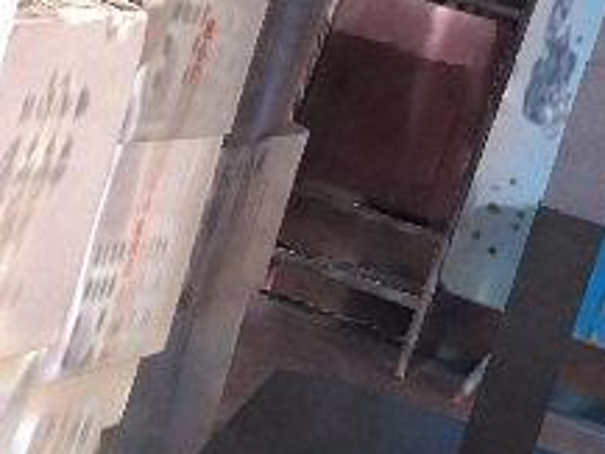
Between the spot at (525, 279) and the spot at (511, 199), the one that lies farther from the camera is the spot at (511, 199).
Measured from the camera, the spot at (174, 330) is 2.80 m away.
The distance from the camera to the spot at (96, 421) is 2.53 m.
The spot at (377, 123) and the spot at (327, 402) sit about 1.44 m from each other.
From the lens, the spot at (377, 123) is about 4.14 m away.
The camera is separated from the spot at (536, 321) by 2.47 m.
